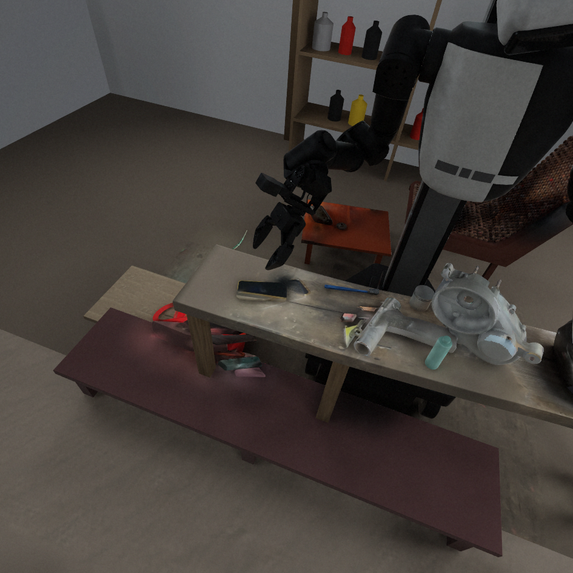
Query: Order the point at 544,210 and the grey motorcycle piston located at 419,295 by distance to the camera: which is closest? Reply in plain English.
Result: It's the grey motorcycle piston located at 419,295.
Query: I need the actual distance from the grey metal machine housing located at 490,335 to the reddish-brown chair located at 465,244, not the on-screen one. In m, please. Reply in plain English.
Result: ~1.06 meters
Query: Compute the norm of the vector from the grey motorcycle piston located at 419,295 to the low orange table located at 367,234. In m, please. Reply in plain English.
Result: Looks like 1.06 meters.
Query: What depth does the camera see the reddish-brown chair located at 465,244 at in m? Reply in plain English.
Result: The reddish-brown chair located at 465,244 sits about 1.85 meters away.
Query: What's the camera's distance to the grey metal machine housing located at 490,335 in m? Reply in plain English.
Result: Approximately 0.92 meters.
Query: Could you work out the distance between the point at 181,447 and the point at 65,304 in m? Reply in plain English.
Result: ~0.98 meters
